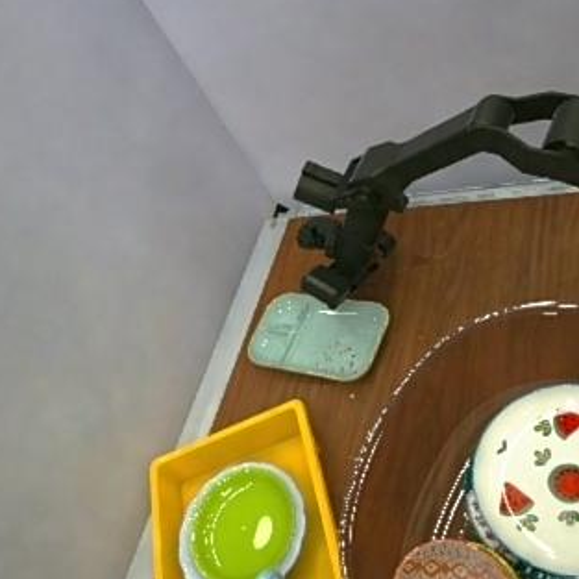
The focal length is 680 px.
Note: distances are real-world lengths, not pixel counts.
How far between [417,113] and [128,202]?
462 millimetres

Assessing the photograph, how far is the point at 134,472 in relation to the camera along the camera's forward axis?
3.220 ft

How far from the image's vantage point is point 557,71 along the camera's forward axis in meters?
0.95

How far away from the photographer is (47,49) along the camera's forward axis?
86.2 cm

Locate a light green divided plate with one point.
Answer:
(359,324)

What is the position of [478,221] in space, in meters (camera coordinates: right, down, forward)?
(0.285, -0.105, 1.071)

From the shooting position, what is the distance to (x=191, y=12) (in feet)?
3.34

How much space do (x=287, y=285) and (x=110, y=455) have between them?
41.2cm

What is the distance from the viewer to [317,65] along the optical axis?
104.2 cm

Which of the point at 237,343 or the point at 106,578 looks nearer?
the point at 106,578

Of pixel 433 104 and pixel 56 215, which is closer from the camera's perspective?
pixel 56 215

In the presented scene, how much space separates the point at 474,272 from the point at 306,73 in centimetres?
39.5

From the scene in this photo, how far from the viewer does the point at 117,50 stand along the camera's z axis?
38.34 inches

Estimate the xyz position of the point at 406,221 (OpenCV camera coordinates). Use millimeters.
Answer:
(188, -112, 1137)

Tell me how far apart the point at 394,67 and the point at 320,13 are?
0.13m

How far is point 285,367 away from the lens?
1031 mm

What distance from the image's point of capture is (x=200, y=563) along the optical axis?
874 millimetres

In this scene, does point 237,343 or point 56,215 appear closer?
point 56,215
